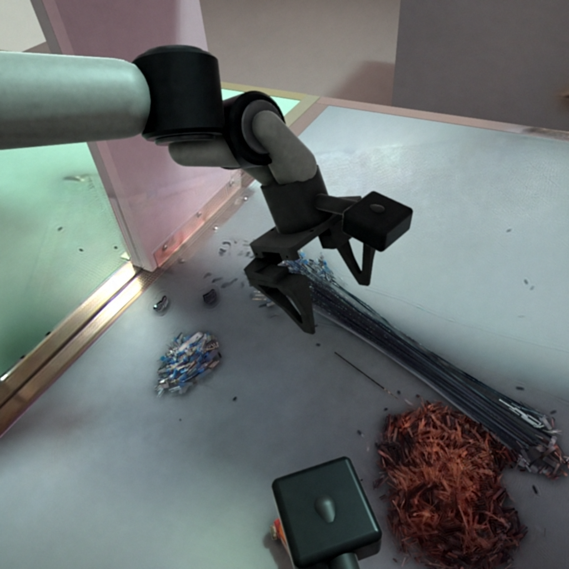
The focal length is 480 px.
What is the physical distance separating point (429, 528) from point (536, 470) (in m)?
0.116

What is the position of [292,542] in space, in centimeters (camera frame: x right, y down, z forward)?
(0.3, 11.3, 21.0)

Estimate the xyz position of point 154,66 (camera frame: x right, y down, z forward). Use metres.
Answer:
(-0.089, -0.150, 0.328)

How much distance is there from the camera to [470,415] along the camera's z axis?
48.0cm

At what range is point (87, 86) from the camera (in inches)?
12.16

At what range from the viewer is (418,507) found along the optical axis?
0.419m

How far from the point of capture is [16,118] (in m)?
0.296

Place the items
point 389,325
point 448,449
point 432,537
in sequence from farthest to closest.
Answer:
point 389,325
point 448,449
point 432,537

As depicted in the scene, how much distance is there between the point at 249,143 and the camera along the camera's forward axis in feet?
1.215

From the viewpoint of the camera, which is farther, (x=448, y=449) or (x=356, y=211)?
(x=448, y=449)

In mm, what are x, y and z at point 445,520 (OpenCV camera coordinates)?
(137, 200, 405)

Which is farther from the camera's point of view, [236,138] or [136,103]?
[236,138]

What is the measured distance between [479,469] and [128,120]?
0.414m

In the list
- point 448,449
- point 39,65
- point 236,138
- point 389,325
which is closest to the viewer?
point 39,65

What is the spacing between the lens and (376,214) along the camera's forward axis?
37.4cm

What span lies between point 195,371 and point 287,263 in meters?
0.204

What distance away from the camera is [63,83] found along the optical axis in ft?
0.992

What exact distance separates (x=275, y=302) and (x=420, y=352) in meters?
0.182

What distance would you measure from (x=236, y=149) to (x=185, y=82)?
2.43 inches

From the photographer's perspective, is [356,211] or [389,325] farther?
[389,325]

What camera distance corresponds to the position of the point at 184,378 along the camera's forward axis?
21.22 inches

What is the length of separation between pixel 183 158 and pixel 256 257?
129mm

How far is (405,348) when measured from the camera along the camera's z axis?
0.530 m
